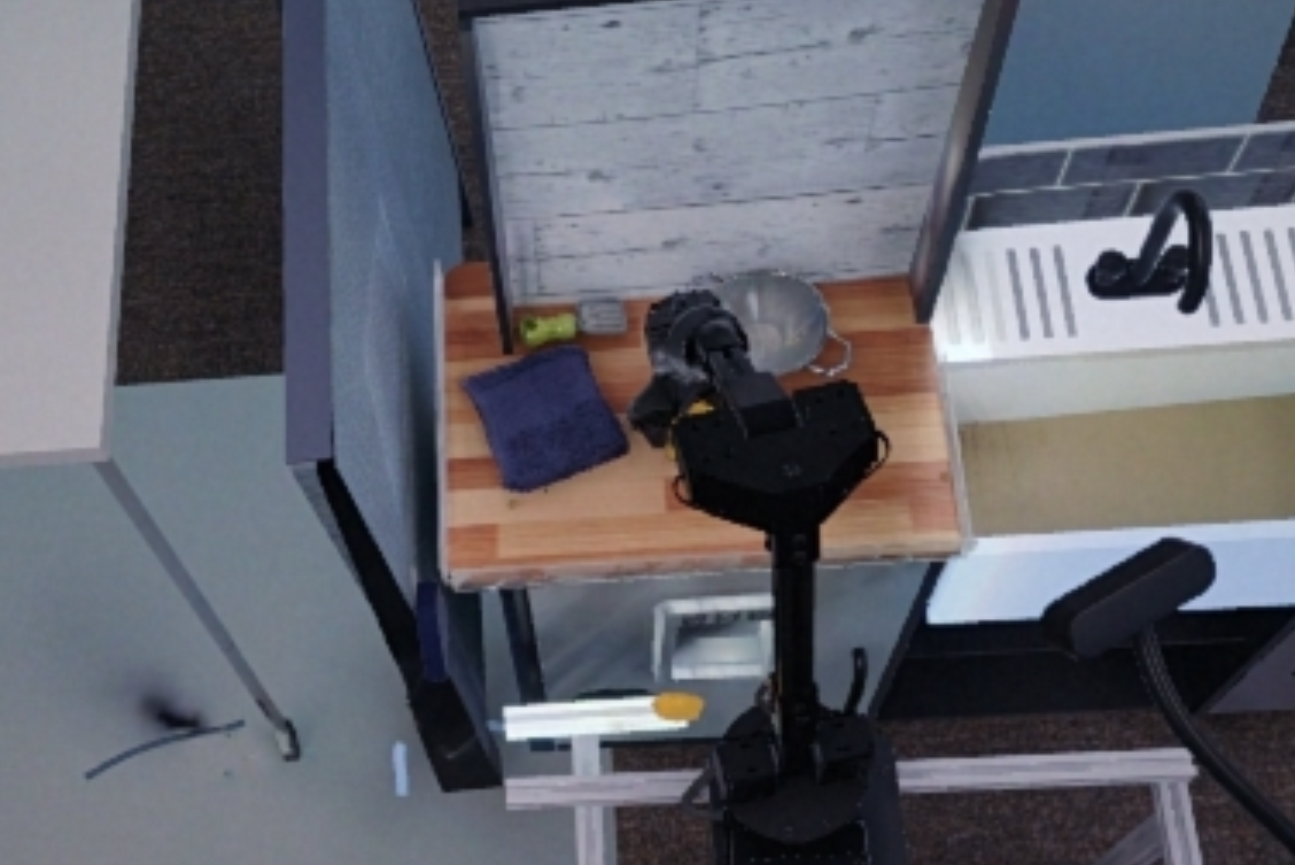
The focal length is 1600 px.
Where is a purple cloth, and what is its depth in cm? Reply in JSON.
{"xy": [552, 404], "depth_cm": 129.0}
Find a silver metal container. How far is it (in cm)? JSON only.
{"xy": [776, 329], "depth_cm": 129.4}
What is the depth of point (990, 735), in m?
1.689
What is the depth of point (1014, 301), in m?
1.278
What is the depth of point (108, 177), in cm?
116.6
